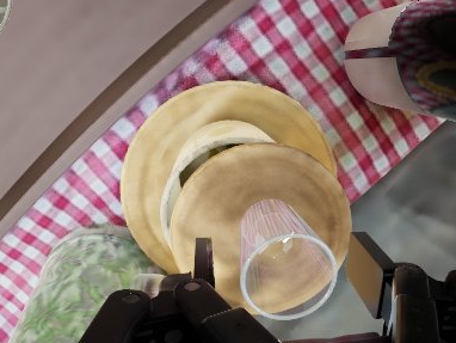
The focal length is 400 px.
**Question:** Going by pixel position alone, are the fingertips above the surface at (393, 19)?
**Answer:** no

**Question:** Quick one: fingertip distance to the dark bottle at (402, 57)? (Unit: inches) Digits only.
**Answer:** 4.8

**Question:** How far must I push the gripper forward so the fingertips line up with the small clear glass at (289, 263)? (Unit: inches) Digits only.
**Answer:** 0.5

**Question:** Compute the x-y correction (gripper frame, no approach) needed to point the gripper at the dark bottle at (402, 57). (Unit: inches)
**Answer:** right by 2.8 and up by 3.5

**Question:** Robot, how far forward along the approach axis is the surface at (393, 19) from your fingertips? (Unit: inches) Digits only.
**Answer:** 2.5

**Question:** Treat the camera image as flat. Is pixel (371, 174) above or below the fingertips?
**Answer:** above

